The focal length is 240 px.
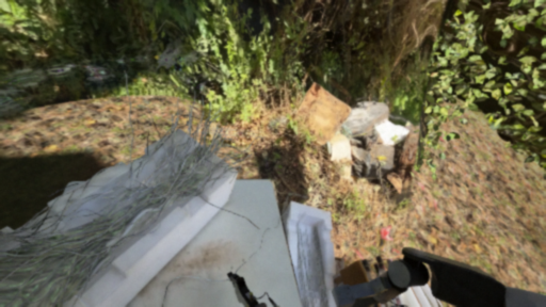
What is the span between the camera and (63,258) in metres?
0.557

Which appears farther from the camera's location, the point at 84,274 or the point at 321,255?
the point at 321,255

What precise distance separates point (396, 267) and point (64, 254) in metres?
0.794

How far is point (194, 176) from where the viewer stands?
0.777 meters

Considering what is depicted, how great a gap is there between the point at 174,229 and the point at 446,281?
2.229ft

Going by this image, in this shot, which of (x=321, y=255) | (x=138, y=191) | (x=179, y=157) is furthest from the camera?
(x=321, y=255)

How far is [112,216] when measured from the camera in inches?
25.62

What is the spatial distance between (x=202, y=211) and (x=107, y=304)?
1.042ft

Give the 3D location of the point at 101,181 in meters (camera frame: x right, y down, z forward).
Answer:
(-0.497, 0.082, 0.683)

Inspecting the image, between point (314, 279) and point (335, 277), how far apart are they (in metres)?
0.164

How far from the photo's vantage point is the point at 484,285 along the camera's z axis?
0.494 meters

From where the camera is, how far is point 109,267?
0.653 meters

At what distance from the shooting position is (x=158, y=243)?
628 mm

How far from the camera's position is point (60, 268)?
1.779ft

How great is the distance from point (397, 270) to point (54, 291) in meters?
0.768

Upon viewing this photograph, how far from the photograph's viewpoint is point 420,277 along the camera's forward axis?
1.809 ft

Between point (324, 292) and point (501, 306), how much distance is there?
104.4cm

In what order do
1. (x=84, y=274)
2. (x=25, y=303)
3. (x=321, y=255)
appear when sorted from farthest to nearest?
(x=321, y=255) > (x=84, y=274) > (x=25, y=303)

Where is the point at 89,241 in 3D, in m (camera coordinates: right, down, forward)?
(-0.465, 0.222, 0.595)

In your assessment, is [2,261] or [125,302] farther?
[125,302]

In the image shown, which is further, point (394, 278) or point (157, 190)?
point (157, 190)

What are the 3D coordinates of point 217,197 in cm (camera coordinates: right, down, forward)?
(-19.8, 15.6, 83.2)

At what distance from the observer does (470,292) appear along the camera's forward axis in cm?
50.0
